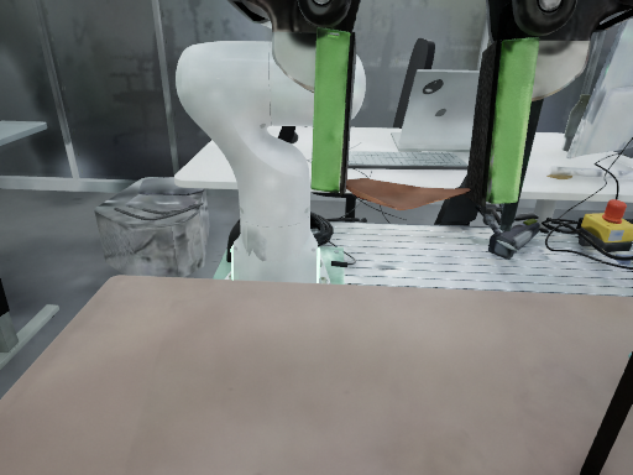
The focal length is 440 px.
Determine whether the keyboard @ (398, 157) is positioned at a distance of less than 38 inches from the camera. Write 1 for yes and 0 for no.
0
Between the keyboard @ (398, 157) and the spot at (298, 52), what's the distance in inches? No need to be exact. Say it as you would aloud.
Forty-seven inches
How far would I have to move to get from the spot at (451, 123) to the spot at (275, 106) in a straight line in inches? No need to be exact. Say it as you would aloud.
Thirty-two inches
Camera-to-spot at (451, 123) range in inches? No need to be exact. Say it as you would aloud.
Forty-nine inches
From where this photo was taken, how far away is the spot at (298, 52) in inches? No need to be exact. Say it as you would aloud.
Four inches
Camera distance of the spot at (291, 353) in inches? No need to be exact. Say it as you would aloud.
Seventeen inches
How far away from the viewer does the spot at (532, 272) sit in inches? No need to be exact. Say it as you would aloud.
Thirty-four inches
